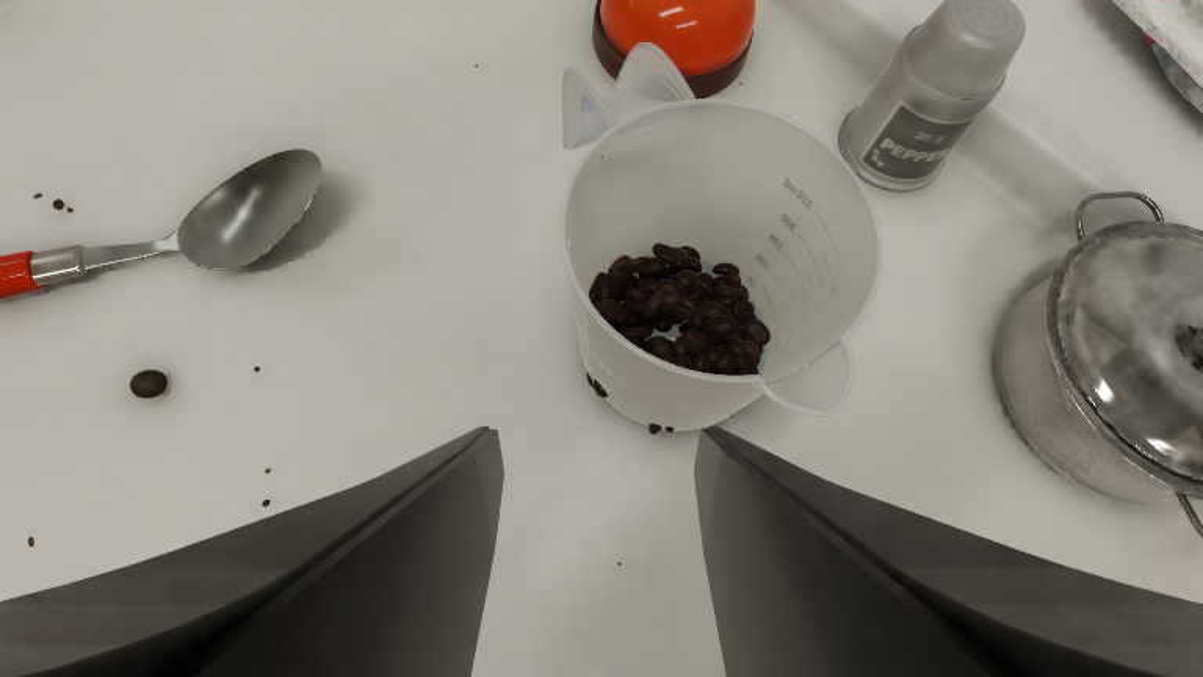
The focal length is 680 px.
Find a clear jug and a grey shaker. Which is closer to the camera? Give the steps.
Clear jug: at (785, 174), depth ≈ 20.2 cm
Grey shaker: at (917, 127), depth ≈ 25.2 cm
Depths: 20.2 < 25.2
Answer: clear jug
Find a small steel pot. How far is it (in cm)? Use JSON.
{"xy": [1037, 381], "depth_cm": 22.9}
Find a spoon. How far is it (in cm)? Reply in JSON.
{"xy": [210, 235], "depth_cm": 25.3}
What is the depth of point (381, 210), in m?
0.26
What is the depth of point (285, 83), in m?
0.28
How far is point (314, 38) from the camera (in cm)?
29.3
